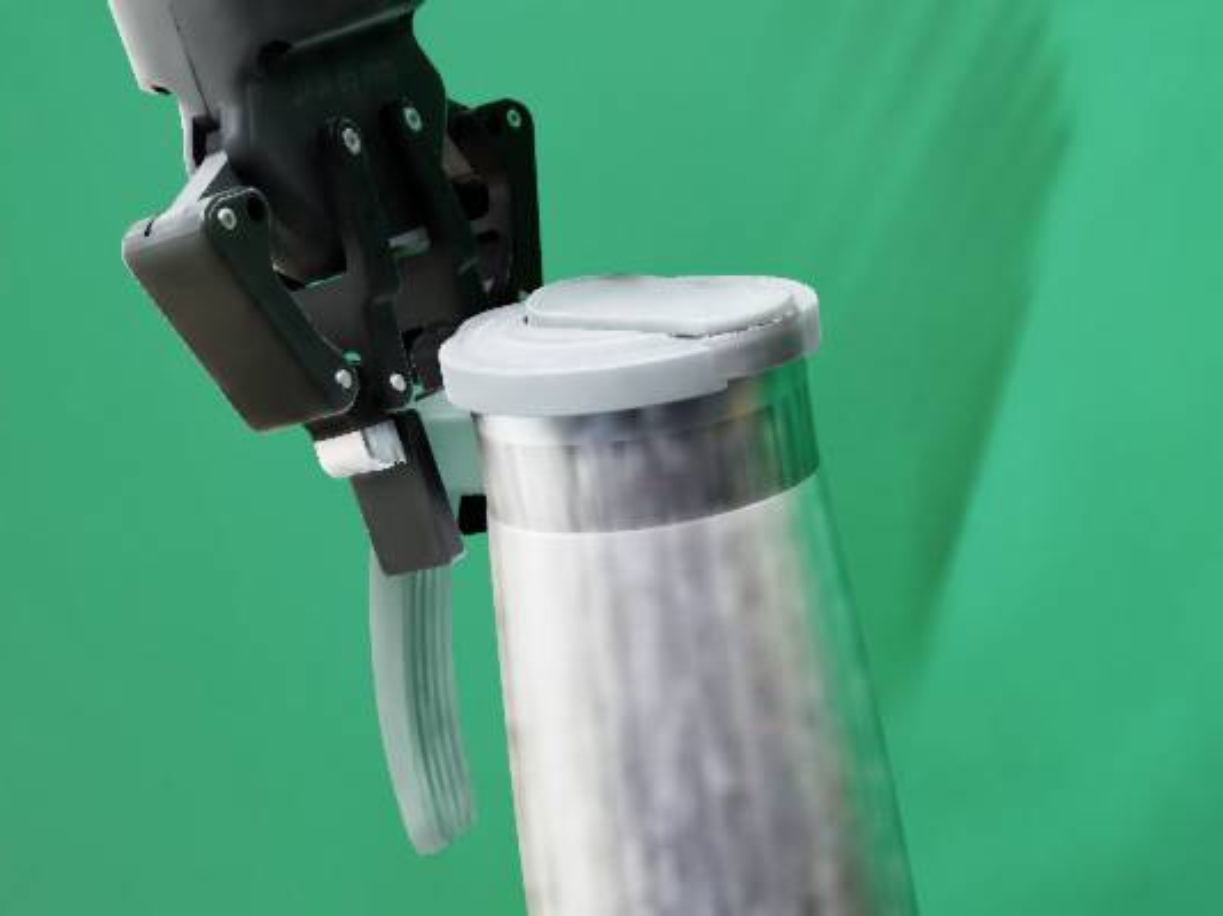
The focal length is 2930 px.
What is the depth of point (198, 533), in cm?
109.0
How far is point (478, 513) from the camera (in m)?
0.721
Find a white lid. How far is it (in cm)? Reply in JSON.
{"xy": [634, 324], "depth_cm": 64.3}
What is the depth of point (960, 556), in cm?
93.0
